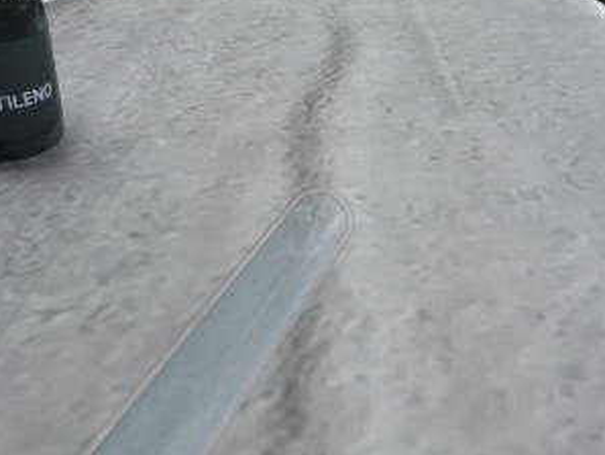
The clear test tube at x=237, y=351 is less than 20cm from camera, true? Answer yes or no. Yes.
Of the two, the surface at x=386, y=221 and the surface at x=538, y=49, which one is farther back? The surface at x=538, y=49.
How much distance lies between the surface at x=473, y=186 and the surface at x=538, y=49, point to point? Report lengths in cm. 9.2cm.
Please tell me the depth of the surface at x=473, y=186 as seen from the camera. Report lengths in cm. 15.5cm.
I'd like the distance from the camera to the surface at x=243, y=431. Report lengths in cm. 10.0cm.
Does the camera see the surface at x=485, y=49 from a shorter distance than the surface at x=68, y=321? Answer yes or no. No.
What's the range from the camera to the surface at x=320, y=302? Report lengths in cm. 12.1cm.
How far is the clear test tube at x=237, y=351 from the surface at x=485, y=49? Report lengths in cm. 15.7cm.
